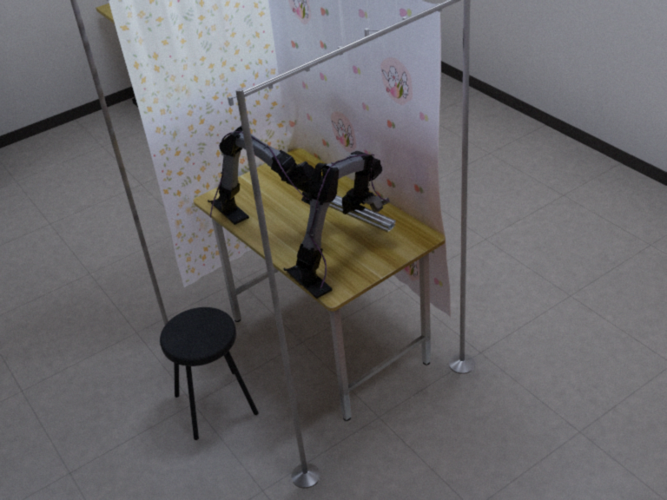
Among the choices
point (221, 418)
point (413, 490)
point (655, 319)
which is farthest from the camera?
point (655, 319)

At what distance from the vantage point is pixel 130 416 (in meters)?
3.87

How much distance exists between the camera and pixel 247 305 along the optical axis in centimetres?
438.6

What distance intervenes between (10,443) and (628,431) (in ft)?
8.77

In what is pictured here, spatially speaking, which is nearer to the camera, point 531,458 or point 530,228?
point 531,458

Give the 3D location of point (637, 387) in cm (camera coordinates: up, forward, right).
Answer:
(-60.2, 375.3, 133.1)

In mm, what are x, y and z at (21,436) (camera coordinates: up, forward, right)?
(-833, 3836, -1395)

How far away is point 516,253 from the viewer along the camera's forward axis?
4525 millimetres

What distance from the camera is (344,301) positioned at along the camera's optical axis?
10.659 feet

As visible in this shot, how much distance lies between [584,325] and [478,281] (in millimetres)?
576

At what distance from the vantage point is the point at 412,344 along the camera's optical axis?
12.518 feet

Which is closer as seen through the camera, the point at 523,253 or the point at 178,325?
the point at 178,325

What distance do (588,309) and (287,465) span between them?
5.416 ft

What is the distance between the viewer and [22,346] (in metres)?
4.29

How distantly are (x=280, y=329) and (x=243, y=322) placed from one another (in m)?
1.32

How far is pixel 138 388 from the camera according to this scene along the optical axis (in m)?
4.00

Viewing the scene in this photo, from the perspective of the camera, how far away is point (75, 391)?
13.195ft
